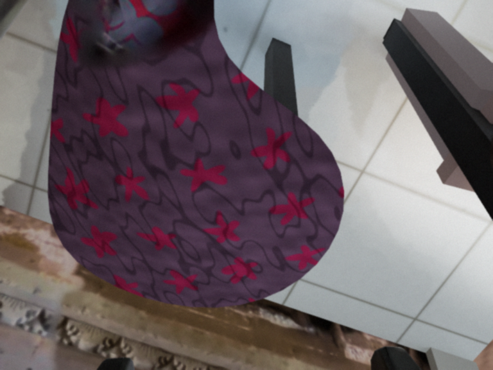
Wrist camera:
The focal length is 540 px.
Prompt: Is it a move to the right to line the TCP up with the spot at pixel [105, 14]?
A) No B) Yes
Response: A) No

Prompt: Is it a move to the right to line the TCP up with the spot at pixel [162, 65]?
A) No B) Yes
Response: A) No

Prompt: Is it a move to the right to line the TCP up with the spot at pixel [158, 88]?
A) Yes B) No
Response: B) No

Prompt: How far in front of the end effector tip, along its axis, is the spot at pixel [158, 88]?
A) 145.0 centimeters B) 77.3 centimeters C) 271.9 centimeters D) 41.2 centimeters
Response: D) 41.2 centimeters

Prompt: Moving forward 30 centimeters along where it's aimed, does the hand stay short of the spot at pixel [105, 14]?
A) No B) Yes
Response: B) Yes

